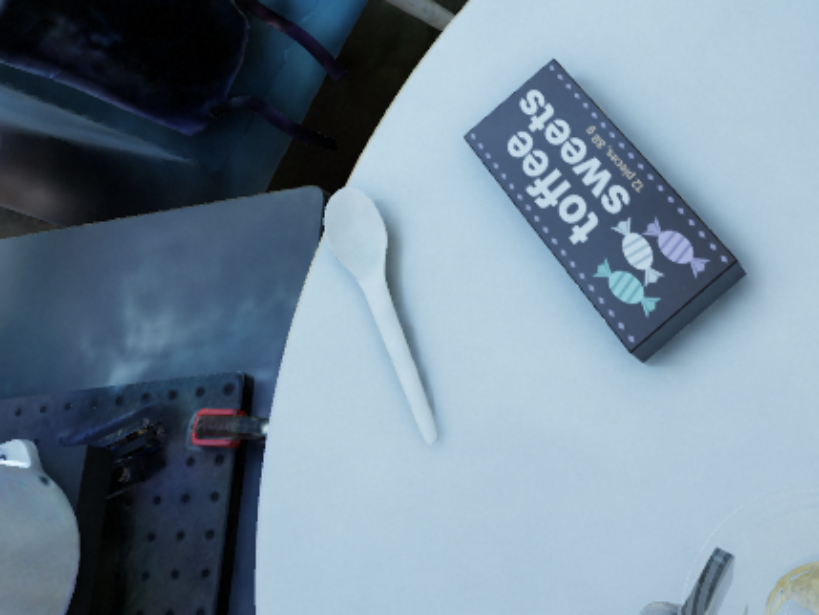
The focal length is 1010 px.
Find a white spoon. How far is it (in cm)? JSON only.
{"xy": [367, 239], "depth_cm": 55.1}
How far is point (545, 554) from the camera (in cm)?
45.1
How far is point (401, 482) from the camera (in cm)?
49.1
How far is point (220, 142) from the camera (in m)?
1.515
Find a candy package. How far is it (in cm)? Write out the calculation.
Position in the image: (550, 136)
Endpoints: (550, 251), (651, 164)
Span in the image = √((651 − 550)² + (251 − 164)²) = 133 px
Actual span ≈ 6.4 cm
Depth = focal length × actual span ÷ span in the image = 1010 × 6.4 ÷ 133 = 48.6 cm
